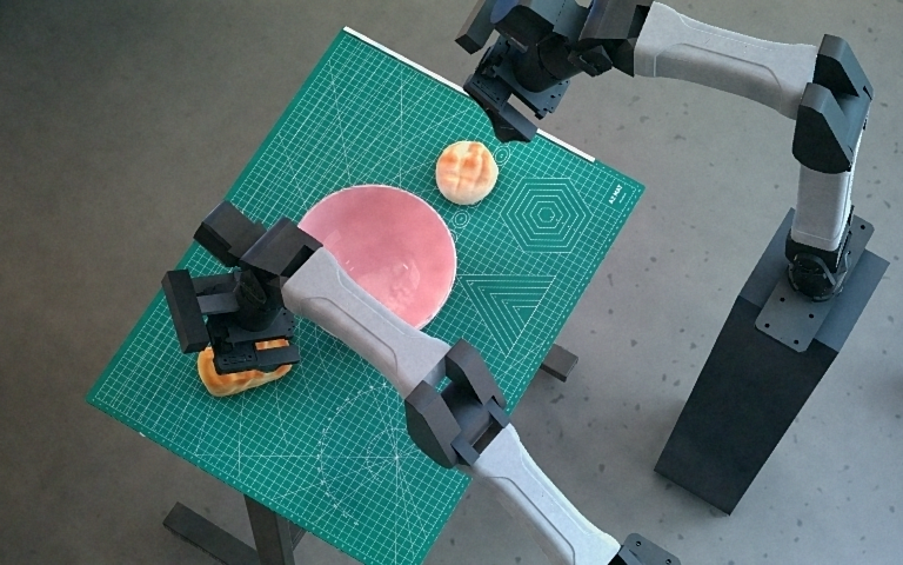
(1) What's the grasp width for the light brown bread at pixel (468, 161) in cm? Round it.
Solution: 8
